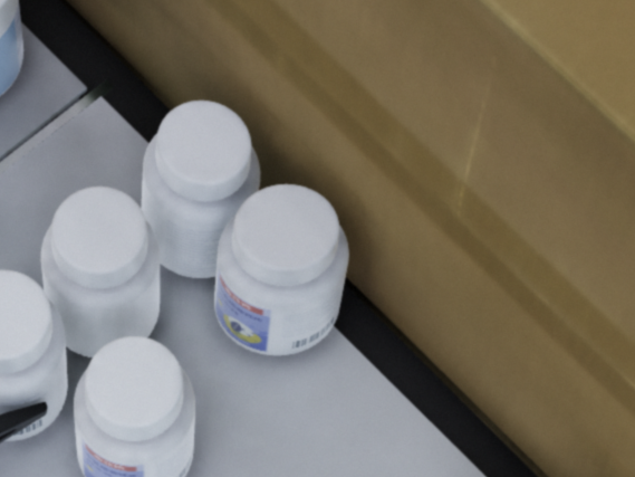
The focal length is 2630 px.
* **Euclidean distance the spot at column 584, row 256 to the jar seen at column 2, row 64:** 33.5 cm
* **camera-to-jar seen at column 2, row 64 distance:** 116.0 cm
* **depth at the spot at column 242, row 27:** 104.8 cm
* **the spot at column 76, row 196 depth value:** 107.4 cm
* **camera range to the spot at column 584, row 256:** 93.5 cm
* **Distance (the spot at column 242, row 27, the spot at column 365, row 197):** 8.7 cm
